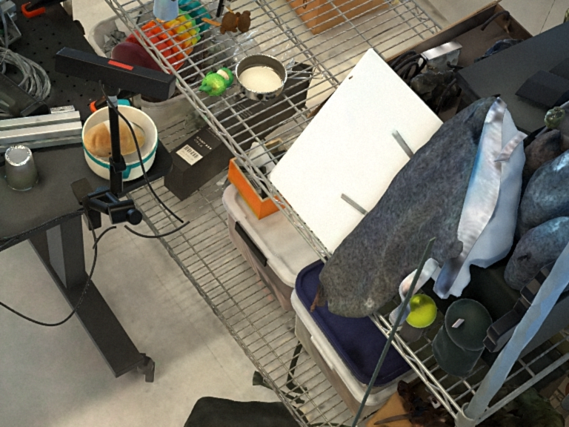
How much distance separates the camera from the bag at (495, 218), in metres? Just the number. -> 1.59
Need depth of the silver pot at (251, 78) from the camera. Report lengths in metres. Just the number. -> 2.04
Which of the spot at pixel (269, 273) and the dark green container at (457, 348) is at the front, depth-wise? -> dark green container at (457, 348)
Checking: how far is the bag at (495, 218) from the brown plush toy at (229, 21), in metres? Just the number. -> 0.75
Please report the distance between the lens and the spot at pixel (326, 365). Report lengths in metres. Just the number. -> 2.31
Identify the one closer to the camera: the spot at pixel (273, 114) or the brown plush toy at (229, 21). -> brown plush toy at (229, 21)
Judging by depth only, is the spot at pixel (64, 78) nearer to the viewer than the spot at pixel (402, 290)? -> No.
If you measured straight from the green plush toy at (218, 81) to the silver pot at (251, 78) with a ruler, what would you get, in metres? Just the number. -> 0.08
